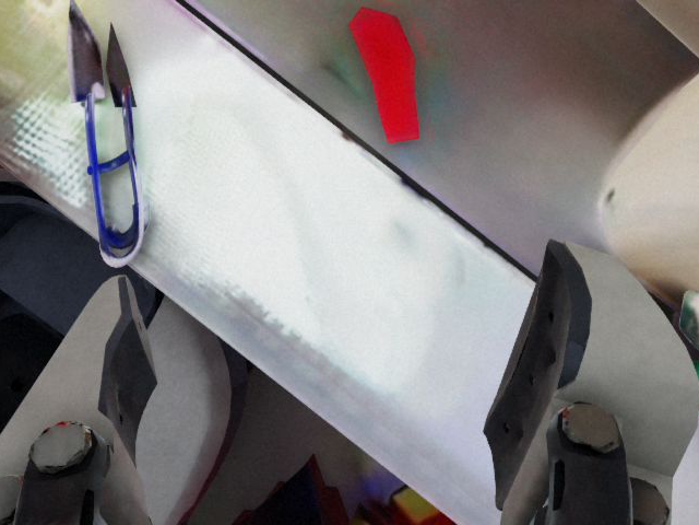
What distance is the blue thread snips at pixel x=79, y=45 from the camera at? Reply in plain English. Seen from the camera, the blue thread snips at pixel x=79, y=45 lies at a depth of 269 mm.
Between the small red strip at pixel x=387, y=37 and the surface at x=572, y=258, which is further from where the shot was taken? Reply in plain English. Comparing how far the surface at x=572, y=258 and the small red strip at pixel x=387, y=37 are from the camera, the farther is the small red strip at pixel x=387, y=37.
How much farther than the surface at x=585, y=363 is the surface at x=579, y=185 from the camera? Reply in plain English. Compared with the surface at x=585, y=363, the surface at x=579, y=185 is farther from the lens by 190 mm.
